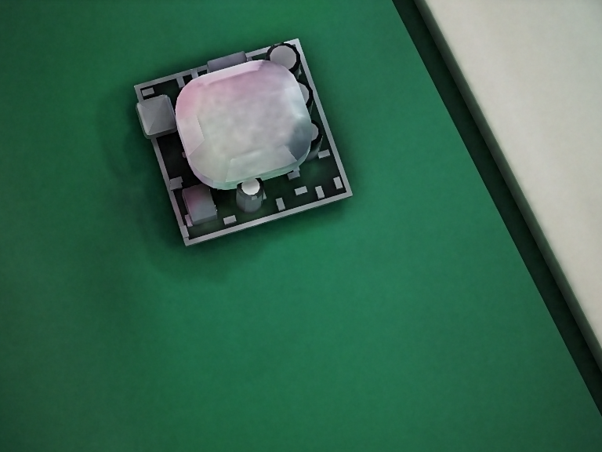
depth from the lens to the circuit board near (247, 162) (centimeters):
37
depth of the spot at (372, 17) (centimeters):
40
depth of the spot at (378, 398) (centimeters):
38
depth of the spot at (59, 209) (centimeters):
39
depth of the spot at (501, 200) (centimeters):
40
